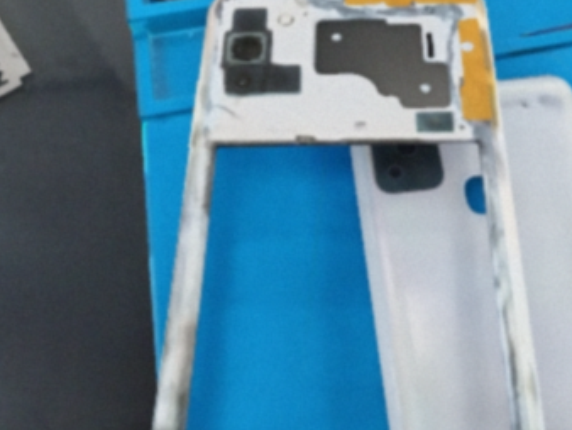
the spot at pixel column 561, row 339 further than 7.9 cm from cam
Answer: yep
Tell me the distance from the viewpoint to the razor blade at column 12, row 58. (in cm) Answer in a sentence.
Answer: The estimated depth of the razor blade at column 12, row 58 from the camera is 21.1 cm.
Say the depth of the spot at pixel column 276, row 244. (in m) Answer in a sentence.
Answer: From the lens, the spot at pixel column 276, row 244 is about 0.169 m away.
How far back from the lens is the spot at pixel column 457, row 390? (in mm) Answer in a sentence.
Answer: The estimated depth of the spot at pixel column 457, row 390 from the camera is 141 mm.
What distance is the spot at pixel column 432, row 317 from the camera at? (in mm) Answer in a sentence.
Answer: The estimated depth of the spot at pixel column 432, row 317 from the camera is 150 mm.
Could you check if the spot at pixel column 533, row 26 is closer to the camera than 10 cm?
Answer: nope
